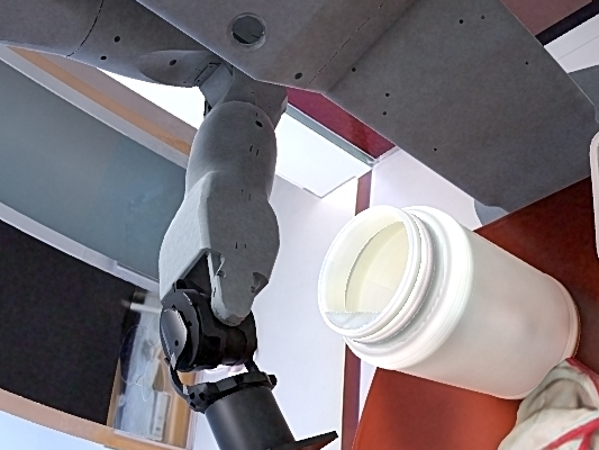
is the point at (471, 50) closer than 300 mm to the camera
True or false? False
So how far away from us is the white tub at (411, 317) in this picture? 323 mm or so.
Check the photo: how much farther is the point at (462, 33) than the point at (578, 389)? 102 mm behind.
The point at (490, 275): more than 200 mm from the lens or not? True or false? True
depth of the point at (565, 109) Depth: 518 mm.
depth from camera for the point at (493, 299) It's about 336 mm away.
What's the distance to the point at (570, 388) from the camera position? The camera is 359 mm from the point at (570, 388).
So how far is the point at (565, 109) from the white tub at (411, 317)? It's about 350 mm.
